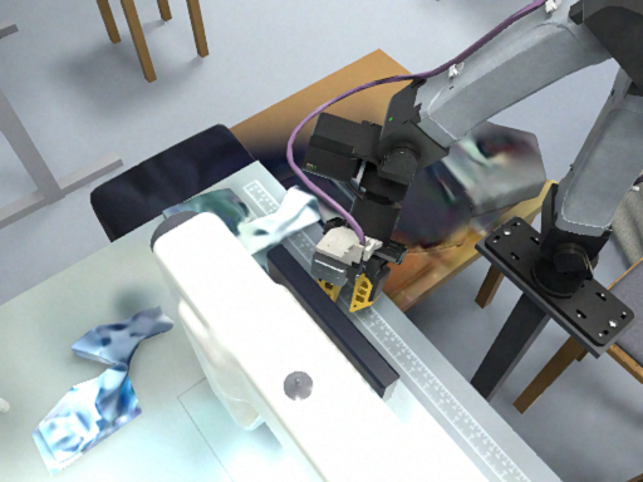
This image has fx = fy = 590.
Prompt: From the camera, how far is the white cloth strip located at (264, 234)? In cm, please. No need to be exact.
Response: The depth is 82 cm.

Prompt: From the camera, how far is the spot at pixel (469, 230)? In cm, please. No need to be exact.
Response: The depth is 109 cm.

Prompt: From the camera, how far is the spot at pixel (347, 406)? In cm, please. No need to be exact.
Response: The depth is 46 cm.

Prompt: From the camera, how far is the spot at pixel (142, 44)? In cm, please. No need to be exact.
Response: The depth is 191 cm.

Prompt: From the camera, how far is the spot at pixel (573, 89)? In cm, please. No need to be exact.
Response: The depth is 202 cm.

